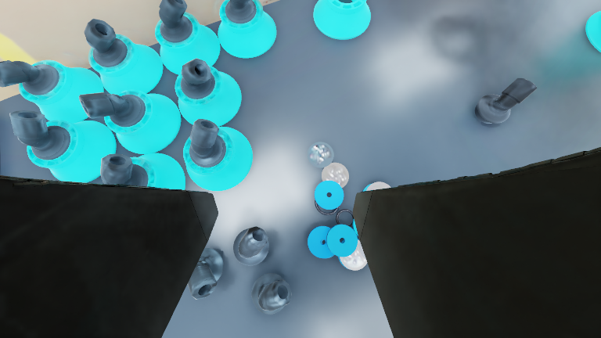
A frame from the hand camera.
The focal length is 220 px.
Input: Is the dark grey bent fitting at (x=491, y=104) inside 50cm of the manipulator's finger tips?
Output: Yes
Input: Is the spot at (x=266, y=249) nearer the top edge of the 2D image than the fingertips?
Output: No
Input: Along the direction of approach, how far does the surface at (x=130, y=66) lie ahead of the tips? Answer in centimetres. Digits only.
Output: 15.1
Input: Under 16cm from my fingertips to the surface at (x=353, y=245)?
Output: Yes
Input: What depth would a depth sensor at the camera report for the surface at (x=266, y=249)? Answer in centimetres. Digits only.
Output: 17.8
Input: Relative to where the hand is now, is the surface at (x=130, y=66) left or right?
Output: left
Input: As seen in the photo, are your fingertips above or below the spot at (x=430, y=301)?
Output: Above
